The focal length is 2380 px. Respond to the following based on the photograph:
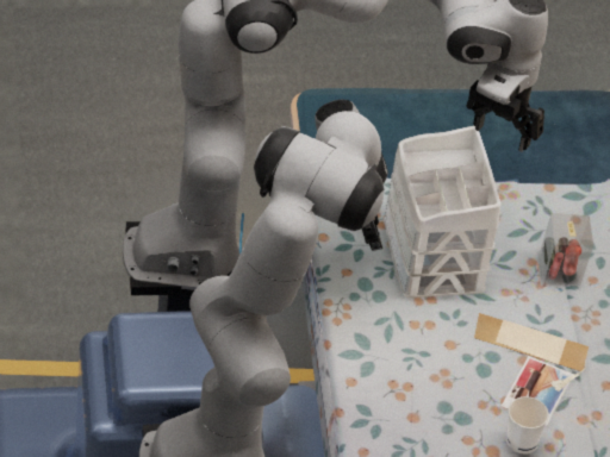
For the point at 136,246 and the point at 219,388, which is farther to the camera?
the point at 136,246

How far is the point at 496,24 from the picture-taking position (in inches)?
162.66

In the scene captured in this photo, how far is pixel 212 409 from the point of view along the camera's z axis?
405.4 cm

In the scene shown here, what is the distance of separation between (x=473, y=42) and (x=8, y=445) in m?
1.337

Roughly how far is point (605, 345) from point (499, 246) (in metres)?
0.307

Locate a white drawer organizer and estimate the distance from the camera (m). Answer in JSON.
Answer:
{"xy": [434, 186], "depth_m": 4.506}

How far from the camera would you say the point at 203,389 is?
406.1cm

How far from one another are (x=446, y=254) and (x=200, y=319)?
2.219 feet

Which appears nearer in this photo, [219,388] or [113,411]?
[219,388]

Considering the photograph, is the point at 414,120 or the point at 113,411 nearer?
the point at 113,411

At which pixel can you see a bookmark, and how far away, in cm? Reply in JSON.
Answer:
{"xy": [528, 342], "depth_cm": 450.9}

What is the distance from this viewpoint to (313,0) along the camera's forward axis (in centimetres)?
404.3

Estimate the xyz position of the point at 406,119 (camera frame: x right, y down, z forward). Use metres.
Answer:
(0.210, -0.225, 4.904)

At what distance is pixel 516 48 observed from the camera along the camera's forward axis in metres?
4.161

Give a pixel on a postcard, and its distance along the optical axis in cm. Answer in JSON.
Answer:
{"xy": [533, 381], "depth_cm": 444.4}

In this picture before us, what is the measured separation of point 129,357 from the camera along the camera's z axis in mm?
4355

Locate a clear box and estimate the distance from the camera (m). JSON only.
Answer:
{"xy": [574, 231], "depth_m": 4.564}

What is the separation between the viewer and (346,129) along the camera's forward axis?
3880 millimetres

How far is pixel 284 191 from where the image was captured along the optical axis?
12.530 ft

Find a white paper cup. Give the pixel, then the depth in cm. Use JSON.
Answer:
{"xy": [520, 439], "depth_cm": 429.5}

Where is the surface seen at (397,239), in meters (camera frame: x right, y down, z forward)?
(0.177, 0.022, 4.573)

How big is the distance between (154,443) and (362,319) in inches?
21.19
